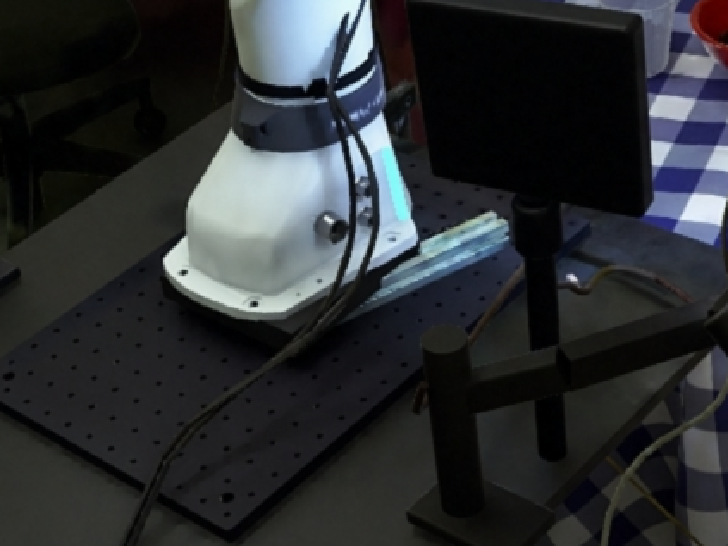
What depth would a depth sensor at the camera report for the spot at (246, 491) (m)?
=> About 1.27 metres
Need to know the nearer one: the spot at (86, 412) or the spot at (642, 198).
=> The spot at (642, 198)
For this image, determine the depth of the spot at (532, 45). (in m)
=> About 1.07 metres
